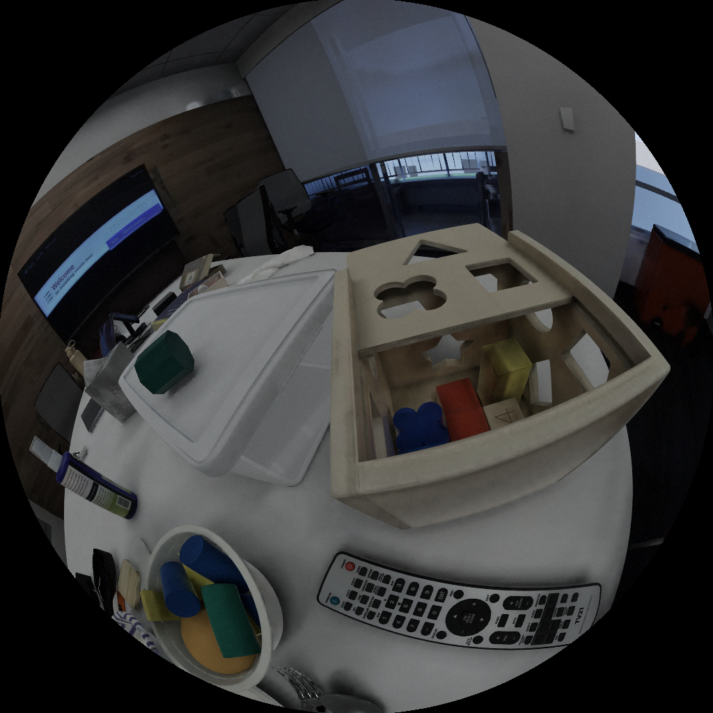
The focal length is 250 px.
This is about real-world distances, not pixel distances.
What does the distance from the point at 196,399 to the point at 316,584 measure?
6.93 inches

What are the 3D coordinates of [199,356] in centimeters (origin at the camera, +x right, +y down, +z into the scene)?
(-14.6, 0.0, 19.8)

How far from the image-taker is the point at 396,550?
0.479ft

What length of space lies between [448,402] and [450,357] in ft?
0.312

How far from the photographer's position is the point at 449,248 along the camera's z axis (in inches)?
6.59

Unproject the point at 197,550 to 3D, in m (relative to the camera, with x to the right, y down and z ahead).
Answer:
(-0.115, 0.140, 0.112)

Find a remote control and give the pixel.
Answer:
[401,590]

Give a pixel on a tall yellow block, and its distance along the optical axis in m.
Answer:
(506, 378), 0.148 m

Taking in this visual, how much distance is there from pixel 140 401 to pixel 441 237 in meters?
0.321

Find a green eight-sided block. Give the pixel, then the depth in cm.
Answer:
(157, 374), 14.9 cm

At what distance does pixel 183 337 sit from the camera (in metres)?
0.250

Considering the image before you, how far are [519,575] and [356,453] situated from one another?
0.177 metres

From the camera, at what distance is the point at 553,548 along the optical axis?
0.100m

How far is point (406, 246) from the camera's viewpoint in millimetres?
184

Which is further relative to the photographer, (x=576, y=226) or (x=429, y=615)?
(x=576, y=226)

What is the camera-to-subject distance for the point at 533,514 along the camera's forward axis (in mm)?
127

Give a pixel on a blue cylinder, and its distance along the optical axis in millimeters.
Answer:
[180,572], 114 millimeters

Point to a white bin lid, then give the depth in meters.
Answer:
(223, 349), 0.190 meters

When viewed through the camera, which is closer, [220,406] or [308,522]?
[220,406]

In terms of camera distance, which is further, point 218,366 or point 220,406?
point 218,366

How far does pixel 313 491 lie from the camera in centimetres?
20.1

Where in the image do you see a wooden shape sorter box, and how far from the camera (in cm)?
(547,435), 5.1 cm

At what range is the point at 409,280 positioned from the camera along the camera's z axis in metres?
0.148
